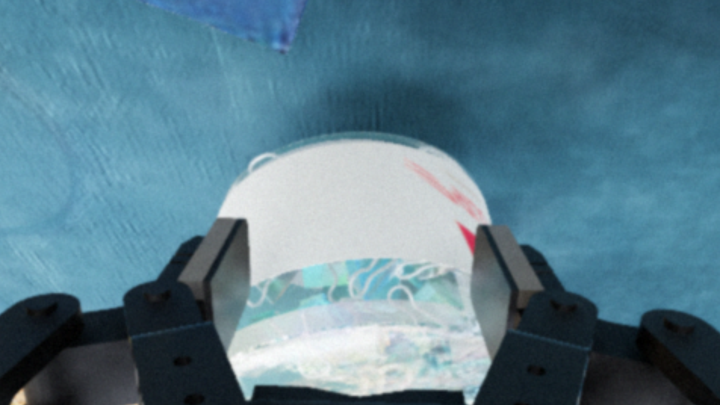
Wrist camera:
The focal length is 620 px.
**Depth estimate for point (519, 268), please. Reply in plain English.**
Somewhere near 12.8 cm.

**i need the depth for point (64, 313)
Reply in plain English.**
Roughly 10.5 cm.

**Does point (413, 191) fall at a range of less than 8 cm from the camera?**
no

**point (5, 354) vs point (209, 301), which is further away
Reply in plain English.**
Point (209, 301) is more distant.

